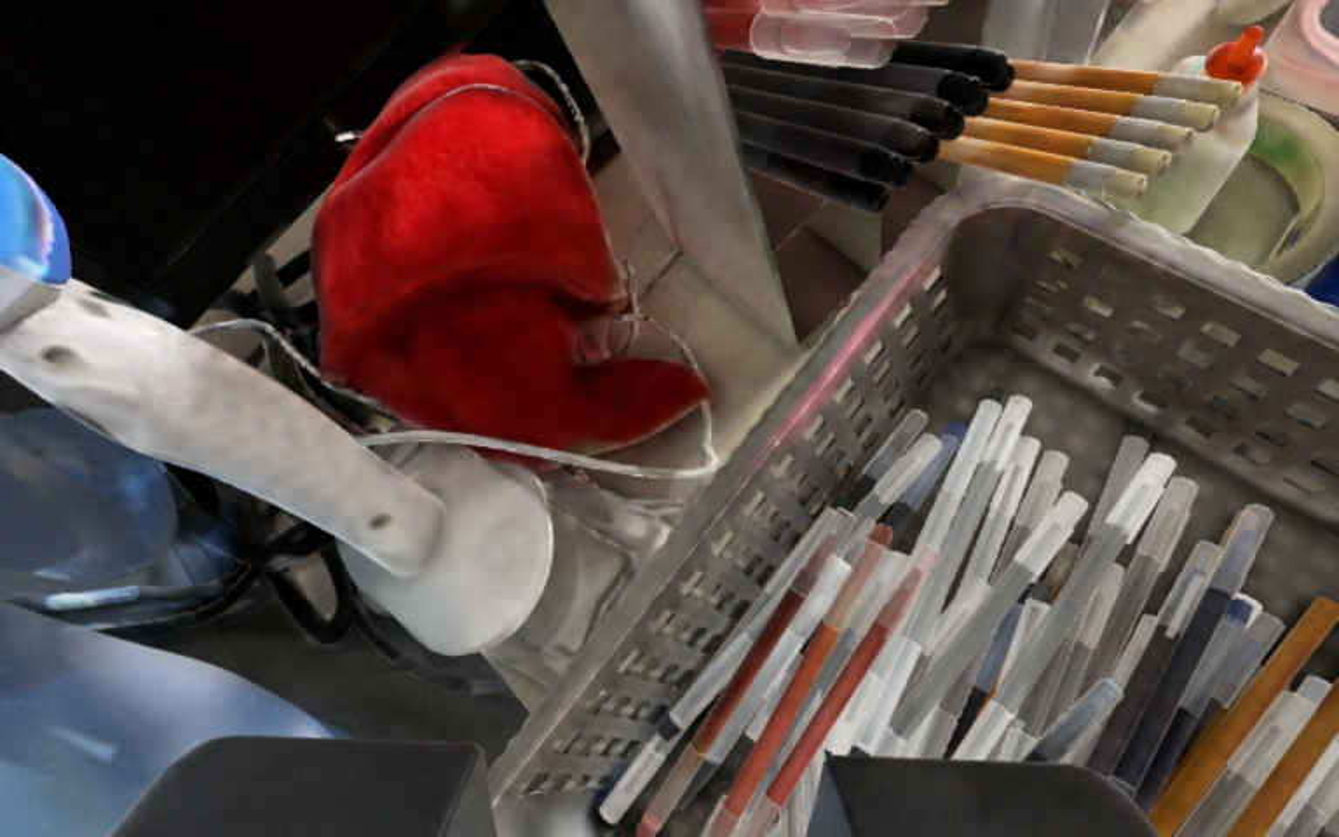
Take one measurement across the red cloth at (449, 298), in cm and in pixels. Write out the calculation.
True span ≈ 13.0 cm
Endpoints: (319, 369), (603, 215)
Span in pixels = √((603 - 319)² + (369 - 215)²) = 323 px
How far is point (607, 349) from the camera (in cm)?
32.7
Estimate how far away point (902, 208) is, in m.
0.317
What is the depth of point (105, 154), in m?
0.276
